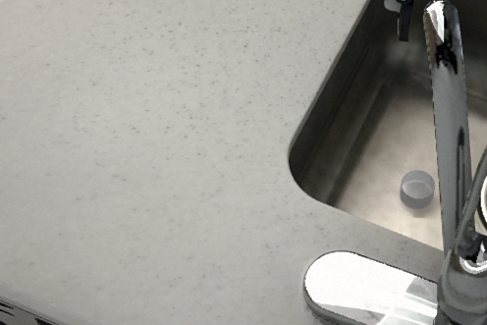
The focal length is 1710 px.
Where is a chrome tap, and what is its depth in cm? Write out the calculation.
Location: (448, 55)
Endpoints: (435, 131), (468, 128)
Span in the image = sqrt((468 - 435)^2 + (131 - 128)^2) = 33 px
Actual span: about 2.4 cm
Depth = focal length * actual span / span in the image = 1710 * 2.4 / 33 = 124.4 cm
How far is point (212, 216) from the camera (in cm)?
132.0
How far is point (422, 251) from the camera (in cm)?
130.7
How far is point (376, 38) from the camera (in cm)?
155.0
